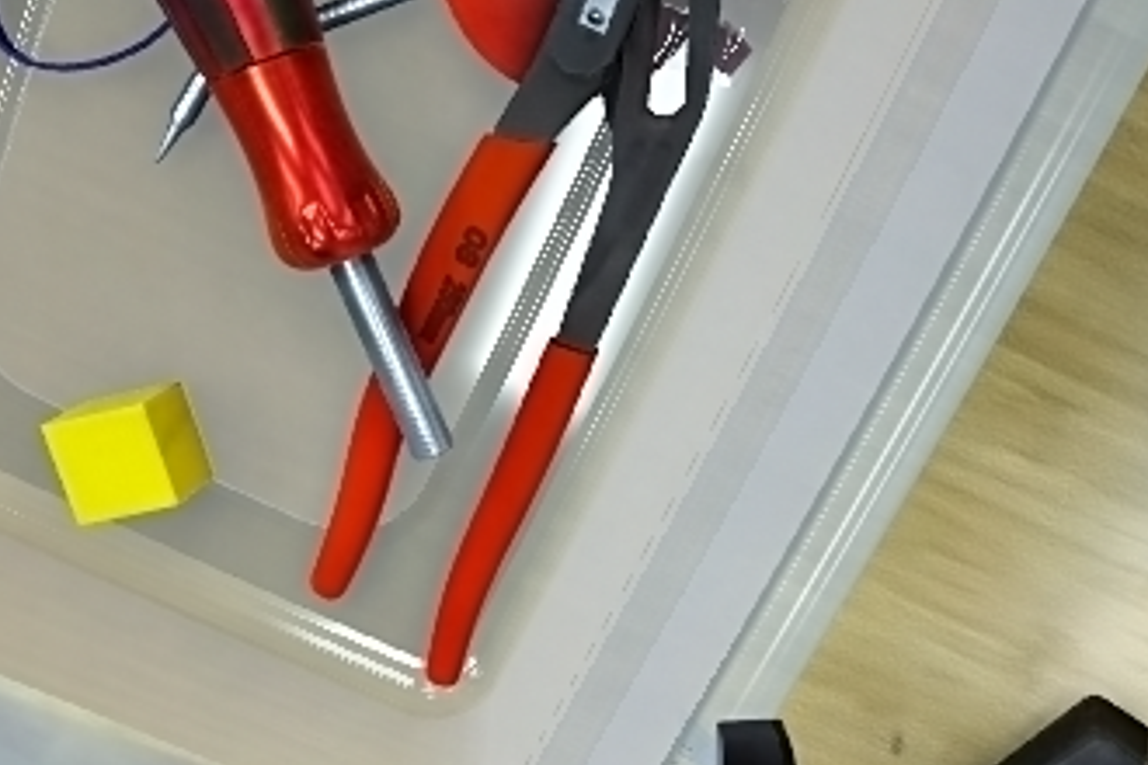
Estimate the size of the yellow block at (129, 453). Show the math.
Real size ≈ 3.3 cm
Opposite edges: (59, 477), (197, 431)
Size in pixels = √((197 − 59)² + (477 − 431)²) = 145 px
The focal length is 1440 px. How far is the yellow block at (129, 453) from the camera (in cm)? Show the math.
Distance = focal length × real size / size in pixels = 1440 × 3.3 / 145 = 32.8 cm
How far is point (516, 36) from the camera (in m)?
0.32
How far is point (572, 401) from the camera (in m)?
0.34
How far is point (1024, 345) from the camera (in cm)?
35.2
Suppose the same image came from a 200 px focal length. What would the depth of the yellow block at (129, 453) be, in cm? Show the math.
Distance = focal length × real size / size in pixels = 200 × 3.3 / 145 = 4.6 cm
